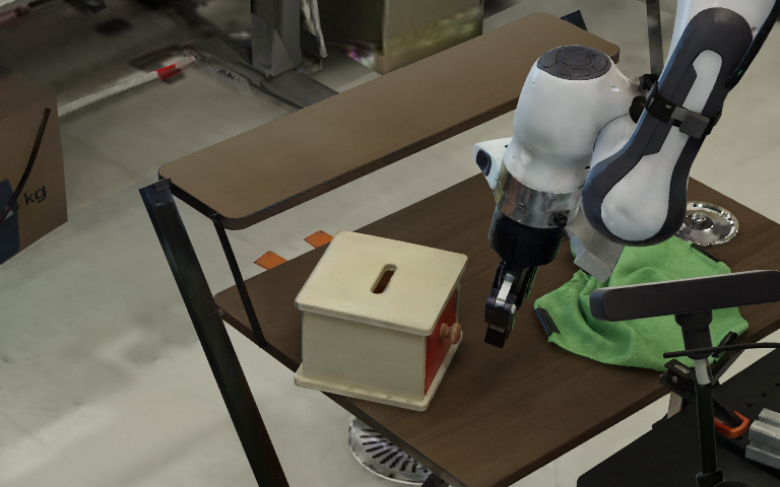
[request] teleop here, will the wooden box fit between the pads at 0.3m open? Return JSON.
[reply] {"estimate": true}
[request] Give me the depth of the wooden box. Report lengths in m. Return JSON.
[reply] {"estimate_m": 2.18}
